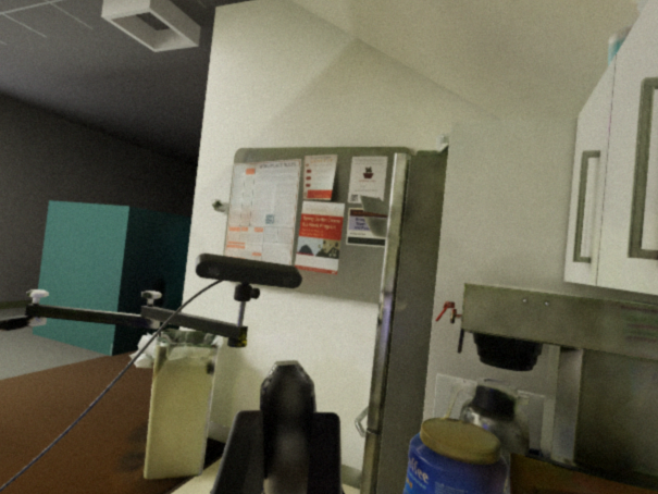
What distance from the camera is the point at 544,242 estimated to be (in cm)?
109.6

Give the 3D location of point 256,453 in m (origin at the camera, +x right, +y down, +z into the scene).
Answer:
(-0.017, 0.047, 0.089)

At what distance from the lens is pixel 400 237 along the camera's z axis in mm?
1321

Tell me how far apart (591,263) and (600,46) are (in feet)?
2.292

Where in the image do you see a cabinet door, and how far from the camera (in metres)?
(593, 130), 0.892 metres

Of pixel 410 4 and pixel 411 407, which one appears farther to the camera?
pixel 410 4

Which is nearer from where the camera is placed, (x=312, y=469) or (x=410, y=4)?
(x=312, y=469)

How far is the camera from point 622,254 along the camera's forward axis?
0.630 metres

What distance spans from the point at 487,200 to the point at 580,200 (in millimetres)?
341

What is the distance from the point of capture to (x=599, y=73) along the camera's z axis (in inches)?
47.43

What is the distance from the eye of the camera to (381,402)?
4.279 feet

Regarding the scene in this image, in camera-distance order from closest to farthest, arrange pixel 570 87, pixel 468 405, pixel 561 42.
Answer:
pixel 468 405, pixel 561 42, pixel 570 87

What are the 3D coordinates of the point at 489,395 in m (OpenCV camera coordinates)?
(0.382, 0.352, 0.934)

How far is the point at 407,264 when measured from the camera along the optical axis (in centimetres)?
129.6

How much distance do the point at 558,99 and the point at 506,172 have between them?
624mm

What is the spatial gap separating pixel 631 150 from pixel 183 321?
2.640 feet

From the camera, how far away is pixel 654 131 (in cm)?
54.7

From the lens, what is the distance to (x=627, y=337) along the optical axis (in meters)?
0.789
